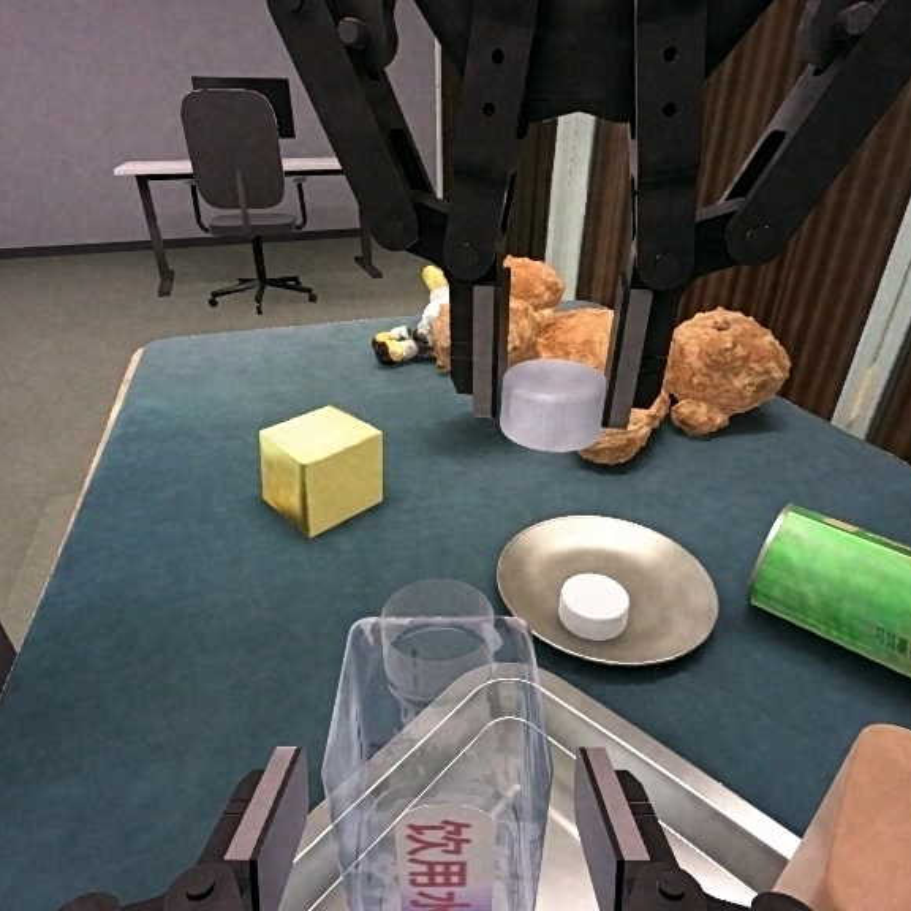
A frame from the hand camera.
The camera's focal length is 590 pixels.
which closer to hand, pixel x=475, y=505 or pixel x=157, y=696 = pixel x=157, y=696
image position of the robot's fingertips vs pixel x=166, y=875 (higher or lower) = higher
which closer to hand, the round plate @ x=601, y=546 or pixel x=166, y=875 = pixel x=166, y=875
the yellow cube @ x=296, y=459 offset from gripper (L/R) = left: 10.4 cm
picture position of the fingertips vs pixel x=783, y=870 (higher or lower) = higher
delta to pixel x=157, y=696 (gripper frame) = left: 15.1 cm, then down: 6.6 cm, then forward: 14.4 cm
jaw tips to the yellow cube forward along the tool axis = 25.7 cm
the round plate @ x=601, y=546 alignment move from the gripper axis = right: 10.6 cm, then down: 2.0 cm
